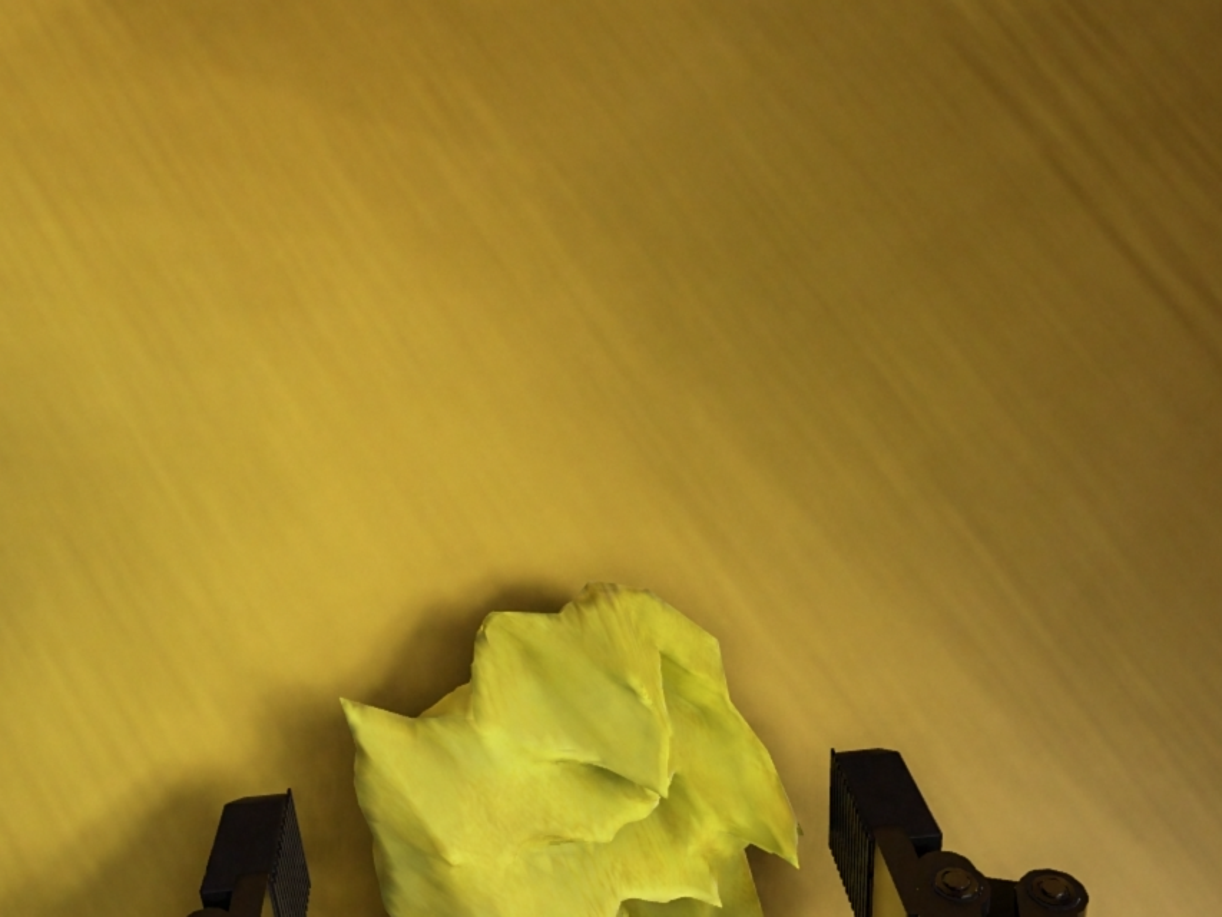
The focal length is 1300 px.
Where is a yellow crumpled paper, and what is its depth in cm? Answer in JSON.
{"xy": [606, 748], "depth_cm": 16.3}
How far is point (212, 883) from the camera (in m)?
0.156
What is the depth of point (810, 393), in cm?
21.3
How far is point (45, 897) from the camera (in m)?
0.195
